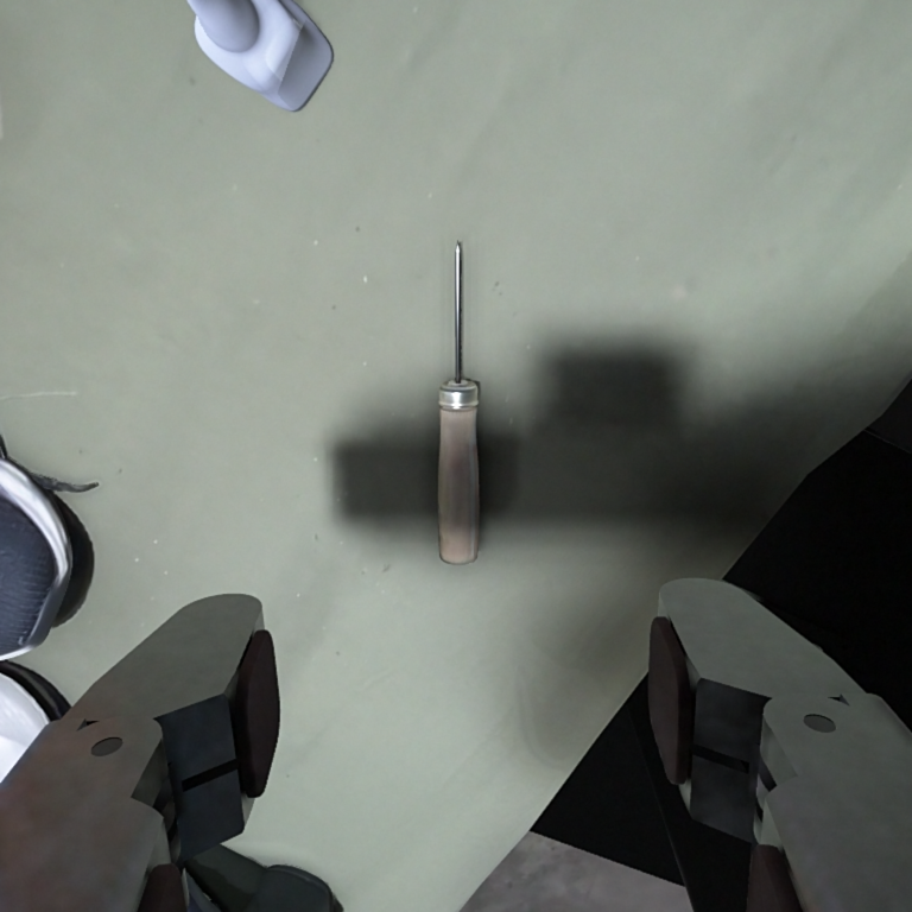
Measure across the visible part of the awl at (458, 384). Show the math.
True size ≈ 14.0 cm
Edge pixels: (458, 243), (458, 564)
Apparent size = 564 - 243 = 321 px
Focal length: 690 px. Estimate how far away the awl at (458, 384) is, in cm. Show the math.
Distance from the camera = focal length · true size / apparent size = 690 · 14.0 / 321 = 30.1 cm
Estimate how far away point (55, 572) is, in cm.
29.9
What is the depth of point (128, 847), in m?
0.096
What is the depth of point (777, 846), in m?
0.096
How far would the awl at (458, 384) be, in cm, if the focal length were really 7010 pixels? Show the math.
Distance from the camera = focal length · true size / apparent size = 7010 · 14.0 / 321 = 305.7 cm
